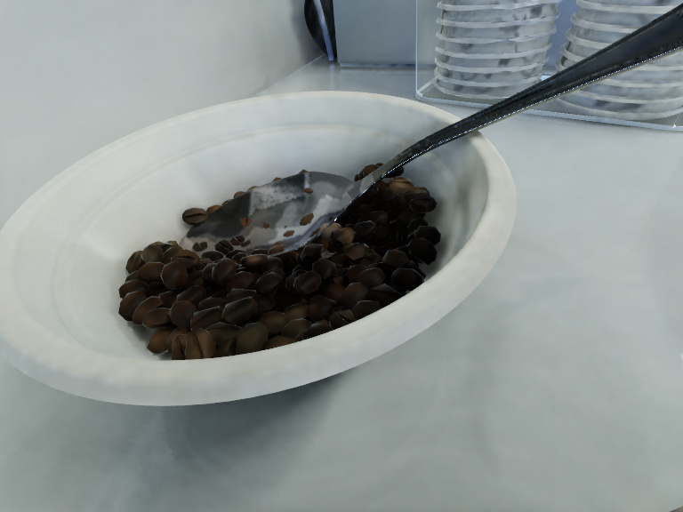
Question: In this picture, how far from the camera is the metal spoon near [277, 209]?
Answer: 15.4 centimeters

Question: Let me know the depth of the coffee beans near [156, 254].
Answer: 12.5 centimeters

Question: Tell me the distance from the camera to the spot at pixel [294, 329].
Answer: 9.5 centimeters

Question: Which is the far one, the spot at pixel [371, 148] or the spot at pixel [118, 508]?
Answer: the spot at pixel [371, 148]

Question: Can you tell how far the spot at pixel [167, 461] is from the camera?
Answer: 9.9 centimeters

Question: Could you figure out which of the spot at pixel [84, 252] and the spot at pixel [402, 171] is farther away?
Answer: the spot at pixel [402, 171]

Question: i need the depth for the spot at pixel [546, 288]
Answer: 13.3 centimeters

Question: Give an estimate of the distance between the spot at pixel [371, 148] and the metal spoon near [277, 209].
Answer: 5.2 centimeters

